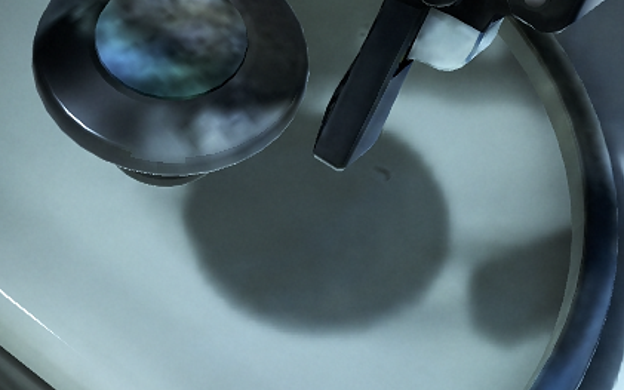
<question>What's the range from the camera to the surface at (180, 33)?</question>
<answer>50.2cm.</answer>
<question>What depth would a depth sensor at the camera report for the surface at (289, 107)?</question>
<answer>50.1cm.</answer>
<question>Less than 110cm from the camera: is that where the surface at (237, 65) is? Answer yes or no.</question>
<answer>Yes.</answer>
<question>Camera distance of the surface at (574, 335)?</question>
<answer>52.7cm.</answer>
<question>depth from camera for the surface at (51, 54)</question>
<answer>50.1cm.</answer>
